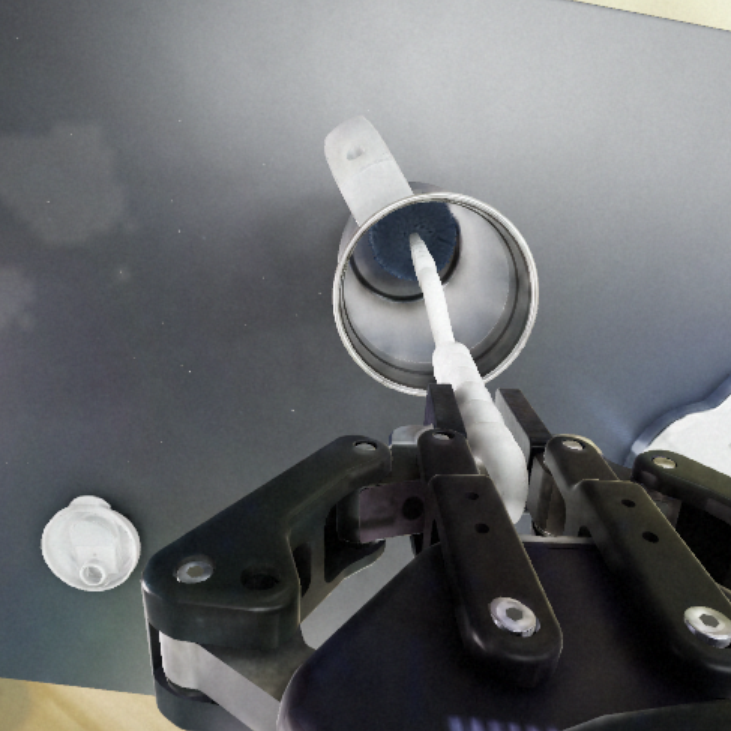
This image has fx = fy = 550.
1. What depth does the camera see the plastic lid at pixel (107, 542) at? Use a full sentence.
The plastic lid at pixel (107, 542) has a depth from the camera of 0.515 m.
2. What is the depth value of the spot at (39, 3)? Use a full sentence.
The depth of the spot at (39, 3) is 0.394 m.
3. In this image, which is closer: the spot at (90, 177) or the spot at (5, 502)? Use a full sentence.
Of the spot at (5, 502) and the spot at (90, 177), the one nearer the lens is the spot at (90, 177).
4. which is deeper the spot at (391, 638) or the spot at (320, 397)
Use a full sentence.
Checking the spot at (391, 638) against the spot at (320, 397), the farther from the camera turns out to be the spot at (320, 397).
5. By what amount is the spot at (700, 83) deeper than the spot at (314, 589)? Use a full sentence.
Relative to the camera, the spot at (700, 83) is deeper than the spot at (314, 589) by 0.298 m.
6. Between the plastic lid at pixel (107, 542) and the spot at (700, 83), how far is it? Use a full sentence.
The spot at (700, 83) and the plastic lid at pixel (107, 542) sit about 0.621 m from each other.
